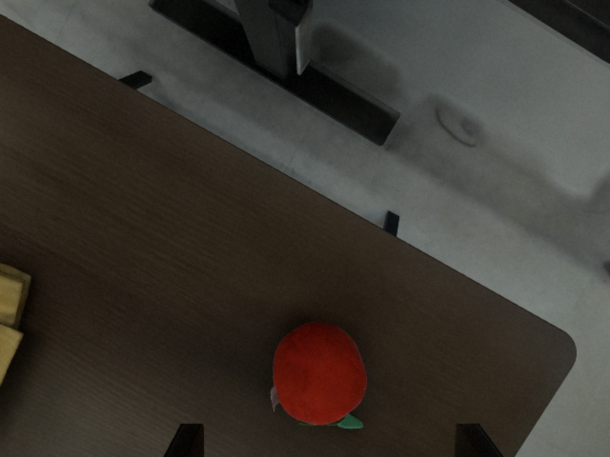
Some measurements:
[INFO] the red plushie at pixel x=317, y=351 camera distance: 19.4 cm.
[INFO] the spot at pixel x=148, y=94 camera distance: 91.2 cm.
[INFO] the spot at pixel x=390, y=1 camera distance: 89.1 cm.
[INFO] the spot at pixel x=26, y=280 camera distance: 22.7 cm.
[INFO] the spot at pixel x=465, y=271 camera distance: 94.5 cm.
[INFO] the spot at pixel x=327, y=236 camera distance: 23.0 cm.
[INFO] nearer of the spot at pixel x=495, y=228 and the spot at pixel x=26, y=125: The spot at pixel x=26, y=125.
